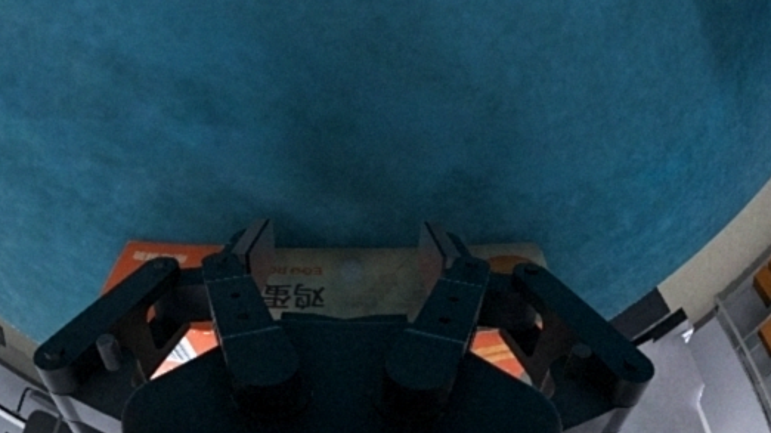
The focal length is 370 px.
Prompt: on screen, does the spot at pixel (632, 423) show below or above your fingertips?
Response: Below.

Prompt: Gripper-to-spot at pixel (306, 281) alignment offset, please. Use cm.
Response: Left 1.8 centimetres / down 2.2 centimetres.

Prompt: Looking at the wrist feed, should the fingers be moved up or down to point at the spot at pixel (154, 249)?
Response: Down.

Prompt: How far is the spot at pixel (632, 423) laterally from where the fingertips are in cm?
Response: Right 30.6 centimetres.

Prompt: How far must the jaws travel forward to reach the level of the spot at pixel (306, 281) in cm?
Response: 0.5 centimetres.

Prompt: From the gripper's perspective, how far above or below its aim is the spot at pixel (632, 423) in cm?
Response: Down 24.9 centimetres.

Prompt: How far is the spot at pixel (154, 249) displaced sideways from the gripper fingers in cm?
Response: Left 10.3 centimetres.

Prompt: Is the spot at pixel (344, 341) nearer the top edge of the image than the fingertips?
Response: No.

